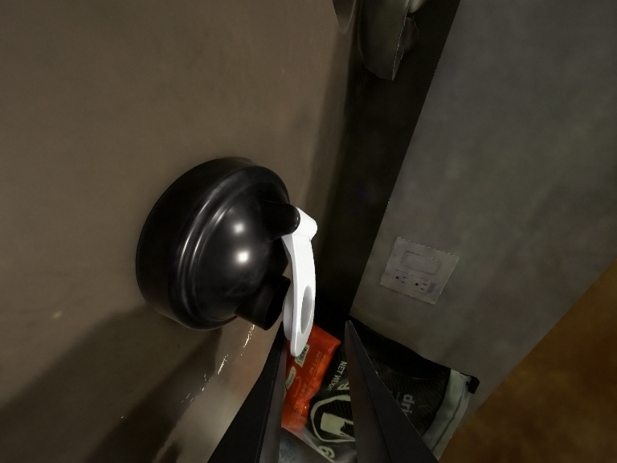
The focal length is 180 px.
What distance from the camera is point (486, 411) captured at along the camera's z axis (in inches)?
15.18

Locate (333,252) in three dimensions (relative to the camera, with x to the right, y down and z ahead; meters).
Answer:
(0.056, 0.049, 0.409)

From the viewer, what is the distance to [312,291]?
0.107m

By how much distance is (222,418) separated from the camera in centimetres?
18.5

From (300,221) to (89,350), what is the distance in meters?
0.089

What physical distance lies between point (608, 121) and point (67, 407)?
552 millimetres

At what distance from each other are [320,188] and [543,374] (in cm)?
49.9

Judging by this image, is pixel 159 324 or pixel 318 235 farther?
pixel 318 235

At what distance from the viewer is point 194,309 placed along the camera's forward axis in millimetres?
76

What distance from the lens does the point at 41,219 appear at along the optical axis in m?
0.046

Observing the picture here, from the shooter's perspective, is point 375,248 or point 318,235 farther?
point 375,248

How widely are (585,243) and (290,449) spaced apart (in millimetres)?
756

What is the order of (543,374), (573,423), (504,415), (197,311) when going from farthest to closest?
(504,415)
(543,374)
(573,423)
(197,311)

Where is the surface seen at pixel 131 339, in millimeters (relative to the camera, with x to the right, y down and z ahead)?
(-75, 46, 76)

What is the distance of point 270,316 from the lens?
0.107 meters

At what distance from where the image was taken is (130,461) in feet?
0.309

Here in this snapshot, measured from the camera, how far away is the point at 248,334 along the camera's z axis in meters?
0.183
